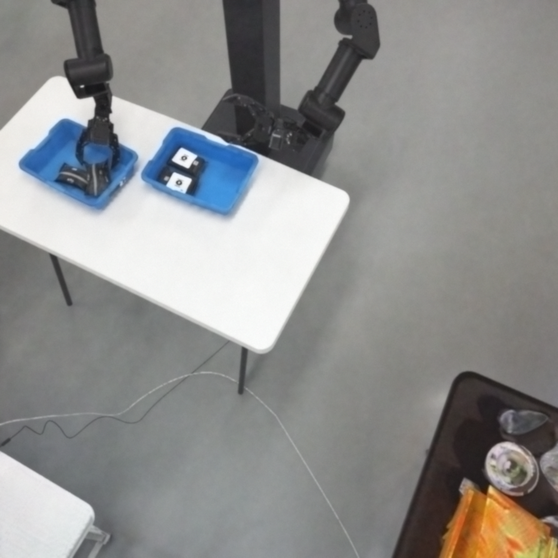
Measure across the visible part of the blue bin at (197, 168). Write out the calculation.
Physical size: about 32.0 cm
Edges: (156, 153), (245, 187)
Size in the image = sqrt((245 - 156)^2 + (187 - 153)^2) = 95 px
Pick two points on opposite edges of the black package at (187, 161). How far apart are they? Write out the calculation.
Physical size: about 7.0 cm
Edges: (182, 172), (192, 153)
Size in the image = sqrt((192 - 182)^2 + (172 - 153)^2) = 21 px
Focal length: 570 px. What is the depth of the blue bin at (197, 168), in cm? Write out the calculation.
Depth = focal length * physical size / size in the image = 570 * 32.0 / 95 = 192.0 cm
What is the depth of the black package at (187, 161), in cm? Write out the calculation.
Depth = focal length * physical size / size in the image = 570 * 7.0 / 21 = 190.0 cm
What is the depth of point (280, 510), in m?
2.123
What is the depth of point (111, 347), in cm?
241.1
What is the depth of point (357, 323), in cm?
247.4
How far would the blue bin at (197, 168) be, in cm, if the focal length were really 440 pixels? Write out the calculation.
Depth = focal length * physical size / size in the image = 440 * 32.0 / 95 = 148.2 cm
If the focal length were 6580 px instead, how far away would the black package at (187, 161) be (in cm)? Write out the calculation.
Depth = focal length * physical size / size in the image = 6580 * 7.0 / 21 = 2193.3 cm
